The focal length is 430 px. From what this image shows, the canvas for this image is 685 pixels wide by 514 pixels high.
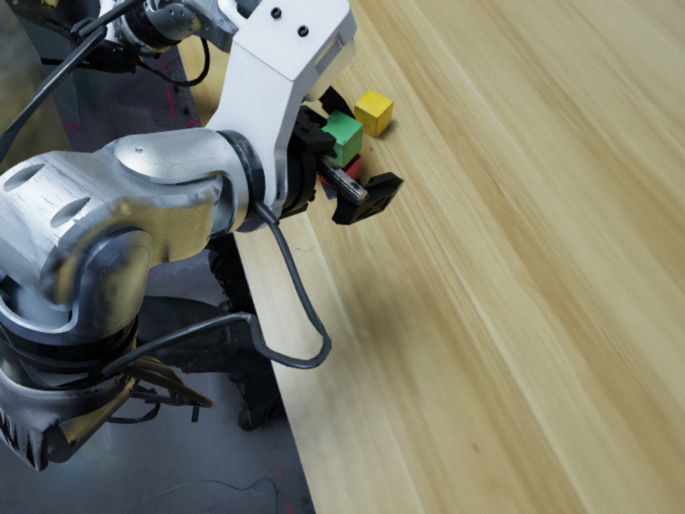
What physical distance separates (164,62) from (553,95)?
5.416 feet

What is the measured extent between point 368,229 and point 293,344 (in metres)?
0.166

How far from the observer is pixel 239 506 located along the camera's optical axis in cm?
105.7

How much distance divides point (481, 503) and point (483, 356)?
0.138m

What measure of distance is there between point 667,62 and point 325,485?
0.782 metres

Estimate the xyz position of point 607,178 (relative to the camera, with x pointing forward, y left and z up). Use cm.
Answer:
(56.6, -35.0, 10.4)

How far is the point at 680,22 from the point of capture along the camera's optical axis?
28.16 inches

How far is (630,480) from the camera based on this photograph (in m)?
0.405

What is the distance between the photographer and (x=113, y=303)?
18.3cm

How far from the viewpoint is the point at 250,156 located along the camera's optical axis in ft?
0.758

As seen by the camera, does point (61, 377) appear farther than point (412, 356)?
No

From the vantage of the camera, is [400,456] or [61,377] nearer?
[61,377]

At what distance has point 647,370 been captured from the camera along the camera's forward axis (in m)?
0.452

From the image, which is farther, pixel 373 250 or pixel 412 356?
pixel 373 250

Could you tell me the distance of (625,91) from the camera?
0.640 meters

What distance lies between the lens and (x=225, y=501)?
3.481 feet

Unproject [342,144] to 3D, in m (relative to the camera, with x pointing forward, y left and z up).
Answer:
(0.471, 0.000, 0.124)

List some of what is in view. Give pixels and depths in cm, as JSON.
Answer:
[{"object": "yellow block", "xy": [367, 114], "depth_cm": 56.5}]
